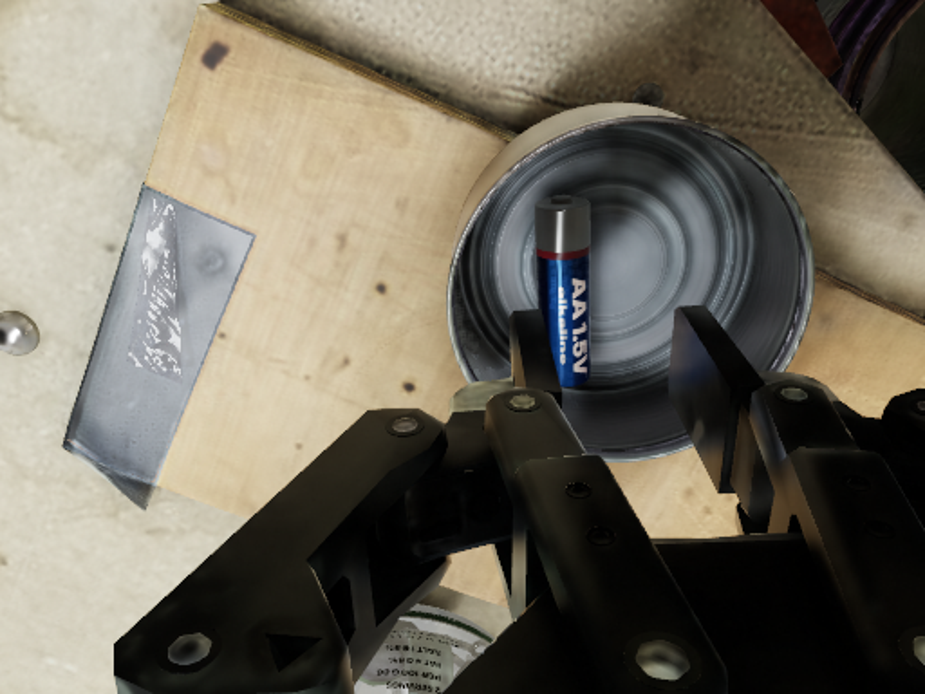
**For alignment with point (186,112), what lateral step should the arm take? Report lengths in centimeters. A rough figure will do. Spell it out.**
left: ten centimetres

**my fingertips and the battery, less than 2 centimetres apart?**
no

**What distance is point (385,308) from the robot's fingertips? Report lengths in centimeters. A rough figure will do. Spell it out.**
eight centimetres

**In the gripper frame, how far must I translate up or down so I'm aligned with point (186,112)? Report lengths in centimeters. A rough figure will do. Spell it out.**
up: four centimetres

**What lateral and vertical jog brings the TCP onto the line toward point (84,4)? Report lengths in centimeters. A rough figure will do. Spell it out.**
left: thirteen centimetres and up: six centimetres

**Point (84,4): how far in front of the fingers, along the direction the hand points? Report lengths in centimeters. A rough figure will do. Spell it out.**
eight centimetres

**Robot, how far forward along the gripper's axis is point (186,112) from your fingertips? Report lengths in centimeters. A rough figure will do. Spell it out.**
six centimetres

